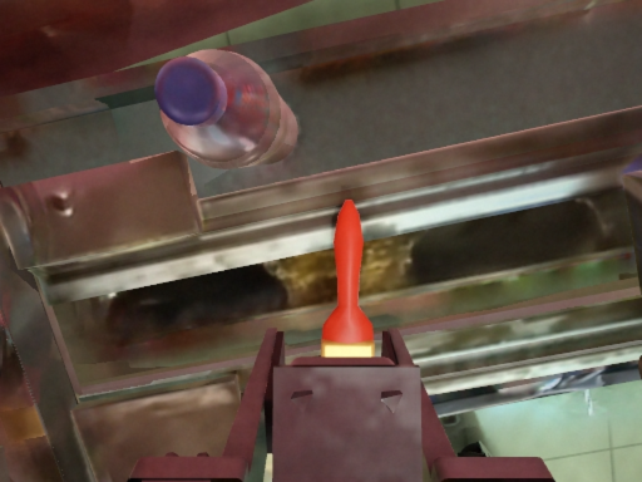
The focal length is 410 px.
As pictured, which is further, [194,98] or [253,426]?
[194,98]

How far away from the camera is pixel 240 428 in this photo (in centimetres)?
11.8

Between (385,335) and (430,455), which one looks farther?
(385,335)

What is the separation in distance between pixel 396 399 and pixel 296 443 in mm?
20

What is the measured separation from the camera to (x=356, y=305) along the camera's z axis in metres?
0.279

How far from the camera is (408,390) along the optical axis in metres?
0.075

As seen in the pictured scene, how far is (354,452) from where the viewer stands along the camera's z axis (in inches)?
2.92

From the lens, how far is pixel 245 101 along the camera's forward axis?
22.8 centimetres

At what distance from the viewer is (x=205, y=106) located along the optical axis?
19.4cm

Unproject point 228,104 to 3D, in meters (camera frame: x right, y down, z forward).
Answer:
(-0.049, -0.072, 0.218)

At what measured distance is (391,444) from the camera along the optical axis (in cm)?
7.4

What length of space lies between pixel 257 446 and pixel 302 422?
0.052 meters

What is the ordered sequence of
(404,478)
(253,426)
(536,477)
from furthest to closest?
(253,426) → (536,477) → (404,478)

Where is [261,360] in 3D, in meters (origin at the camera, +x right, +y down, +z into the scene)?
(-0.021, 0.043, 0.148)

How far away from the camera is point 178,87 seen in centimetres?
19.3

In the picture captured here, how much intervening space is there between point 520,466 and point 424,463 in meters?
0.024

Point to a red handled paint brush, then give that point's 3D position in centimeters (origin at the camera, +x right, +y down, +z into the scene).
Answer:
[352, 321], at (2.2, 5.5, 27.8)
